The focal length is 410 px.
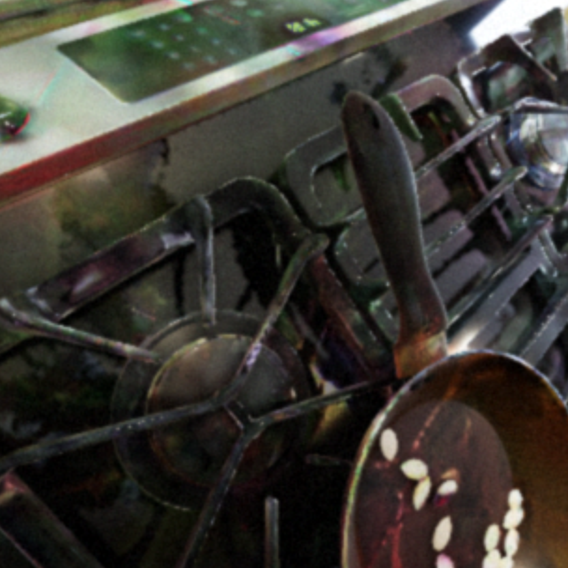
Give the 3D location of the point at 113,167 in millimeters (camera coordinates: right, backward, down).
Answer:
(-101, -277, -69)

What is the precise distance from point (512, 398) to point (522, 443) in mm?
39

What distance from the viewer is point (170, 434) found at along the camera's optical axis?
231mm

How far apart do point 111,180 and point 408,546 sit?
0.957 feet

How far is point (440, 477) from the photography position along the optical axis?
0.254 m

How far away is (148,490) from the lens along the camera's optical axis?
0.791 ft

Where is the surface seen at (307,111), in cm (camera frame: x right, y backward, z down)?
(2.4, -34.0, -13.4)

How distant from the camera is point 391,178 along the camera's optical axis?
8.48 inches

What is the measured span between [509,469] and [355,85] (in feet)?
1.098

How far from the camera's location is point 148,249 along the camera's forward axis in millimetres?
246

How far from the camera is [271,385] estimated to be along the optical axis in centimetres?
25.5

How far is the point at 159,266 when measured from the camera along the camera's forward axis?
0.275 m

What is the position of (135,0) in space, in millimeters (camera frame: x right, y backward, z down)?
(-125, -407, -247)

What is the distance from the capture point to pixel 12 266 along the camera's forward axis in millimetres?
246

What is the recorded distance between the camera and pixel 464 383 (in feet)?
0.867
